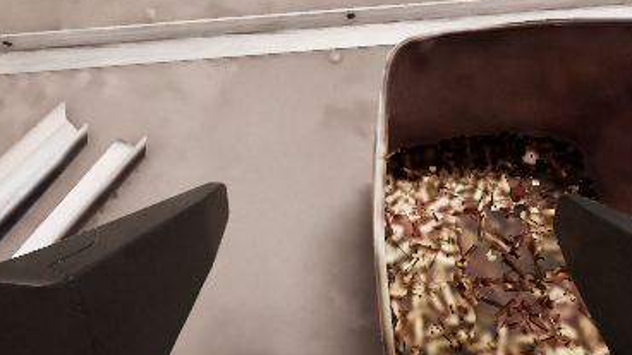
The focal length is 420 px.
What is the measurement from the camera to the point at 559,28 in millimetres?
114

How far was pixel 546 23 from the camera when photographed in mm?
112

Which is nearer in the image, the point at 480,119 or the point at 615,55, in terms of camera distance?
the point at 615,55

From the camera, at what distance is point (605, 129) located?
17.6 centimetres

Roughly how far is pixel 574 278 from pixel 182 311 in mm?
89

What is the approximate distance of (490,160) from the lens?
204mm

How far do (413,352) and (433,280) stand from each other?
0.105ft

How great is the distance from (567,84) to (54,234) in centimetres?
29.6

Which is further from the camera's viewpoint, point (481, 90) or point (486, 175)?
point (486, 175)

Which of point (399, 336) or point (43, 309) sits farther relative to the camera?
point (399, 336)

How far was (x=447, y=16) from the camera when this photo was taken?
0.285 metres

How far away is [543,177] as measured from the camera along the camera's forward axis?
0.649 feet

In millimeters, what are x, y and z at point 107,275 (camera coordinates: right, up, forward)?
(-32, -15, 72)

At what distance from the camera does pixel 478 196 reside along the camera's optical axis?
7.84 inches

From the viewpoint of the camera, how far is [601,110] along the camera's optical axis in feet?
0.556

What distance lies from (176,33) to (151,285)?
10.15 inches

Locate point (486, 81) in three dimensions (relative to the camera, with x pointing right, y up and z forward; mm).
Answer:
(64, 36, 149)
